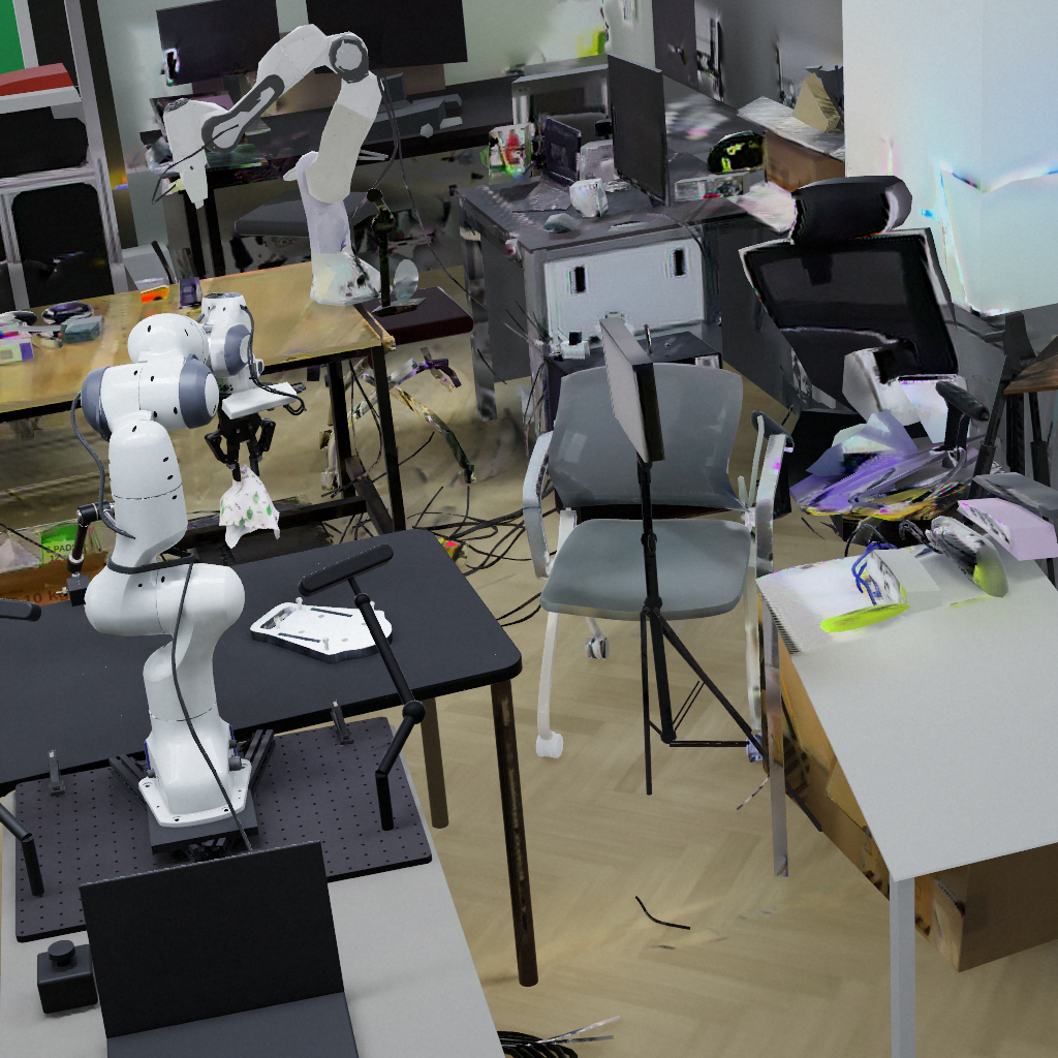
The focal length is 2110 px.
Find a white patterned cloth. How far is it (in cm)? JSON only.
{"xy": [239, 510], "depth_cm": 389.5}
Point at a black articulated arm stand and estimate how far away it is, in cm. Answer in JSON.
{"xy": [76, 586], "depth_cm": 427.3}
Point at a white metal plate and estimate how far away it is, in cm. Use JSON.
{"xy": [342, 636], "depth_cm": 400.5}
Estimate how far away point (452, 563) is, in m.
4.312
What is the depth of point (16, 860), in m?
3.419
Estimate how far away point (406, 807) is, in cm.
346.3
